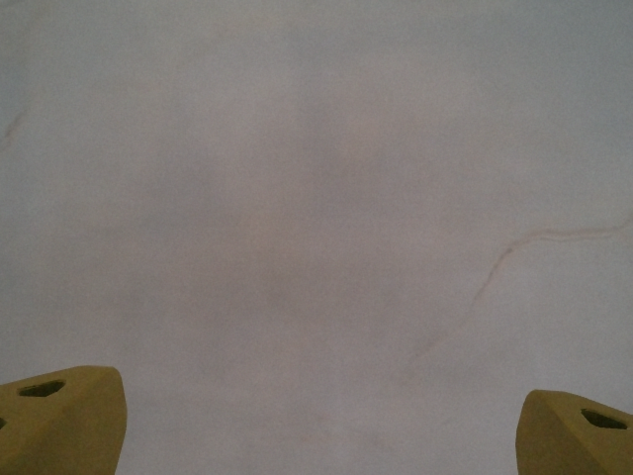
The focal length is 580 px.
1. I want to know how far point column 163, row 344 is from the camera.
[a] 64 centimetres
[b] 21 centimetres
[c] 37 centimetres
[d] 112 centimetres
b
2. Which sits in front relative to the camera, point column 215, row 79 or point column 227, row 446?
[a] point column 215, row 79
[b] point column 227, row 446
b
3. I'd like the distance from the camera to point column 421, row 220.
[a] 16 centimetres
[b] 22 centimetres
b
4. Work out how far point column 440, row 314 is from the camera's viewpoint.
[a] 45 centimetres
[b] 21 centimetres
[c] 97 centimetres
b
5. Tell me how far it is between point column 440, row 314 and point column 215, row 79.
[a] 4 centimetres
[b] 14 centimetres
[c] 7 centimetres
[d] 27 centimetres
b
